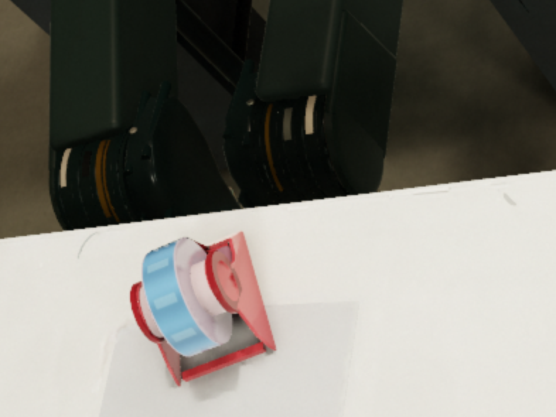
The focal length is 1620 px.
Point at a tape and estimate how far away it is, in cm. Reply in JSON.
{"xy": [173, 308], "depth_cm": 103.4}
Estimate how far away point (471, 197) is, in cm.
103.3
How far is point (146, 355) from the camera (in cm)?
112.2
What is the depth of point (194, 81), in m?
1.951
